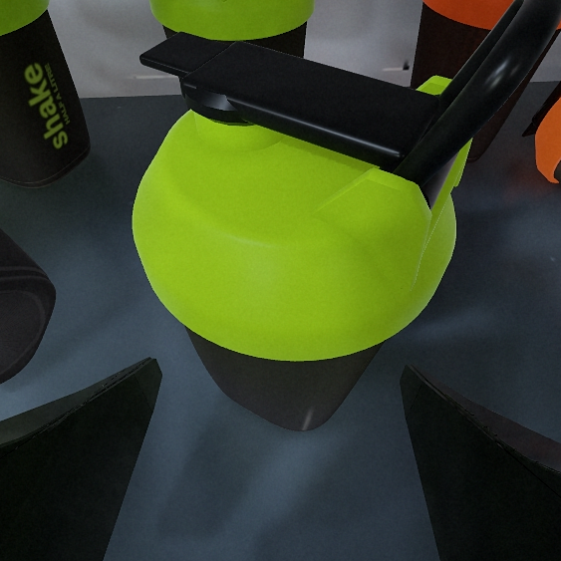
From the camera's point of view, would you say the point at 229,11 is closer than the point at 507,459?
No

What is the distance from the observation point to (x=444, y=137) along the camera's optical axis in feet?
0.20

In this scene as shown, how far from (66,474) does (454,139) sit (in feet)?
0.34

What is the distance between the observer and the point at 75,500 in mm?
99

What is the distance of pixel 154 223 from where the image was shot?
0.309 feet

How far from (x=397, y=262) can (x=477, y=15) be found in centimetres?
19.5

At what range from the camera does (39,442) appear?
3.33 inches

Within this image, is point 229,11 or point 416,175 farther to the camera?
point 229,11

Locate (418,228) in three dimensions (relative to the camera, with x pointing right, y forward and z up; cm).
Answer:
(2.4, 7.2, 0.9)

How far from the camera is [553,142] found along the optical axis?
0.772 feet

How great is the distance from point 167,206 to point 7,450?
2.16 inches

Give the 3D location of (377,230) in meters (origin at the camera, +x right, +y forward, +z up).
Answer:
(0.018, 0.077, 0.009)

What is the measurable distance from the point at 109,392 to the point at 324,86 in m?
0.09

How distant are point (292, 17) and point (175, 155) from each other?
0.14 metres

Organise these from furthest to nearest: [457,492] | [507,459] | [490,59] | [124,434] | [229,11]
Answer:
[229,11] > [124,434] > [457,492] > [507,459] > [490,59]

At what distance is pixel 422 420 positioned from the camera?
4.86 inches

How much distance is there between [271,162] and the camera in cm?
9.3

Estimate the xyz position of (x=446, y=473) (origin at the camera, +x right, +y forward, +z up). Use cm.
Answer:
(4.3, 10.6, -5.0)

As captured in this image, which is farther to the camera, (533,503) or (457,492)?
(457,492)

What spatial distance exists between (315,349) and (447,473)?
0.05m

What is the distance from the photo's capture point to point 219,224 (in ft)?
0.27

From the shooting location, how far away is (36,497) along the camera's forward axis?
0.09 metres

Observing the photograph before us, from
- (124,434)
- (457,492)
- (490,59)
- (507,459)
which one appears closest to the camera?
(490,59)
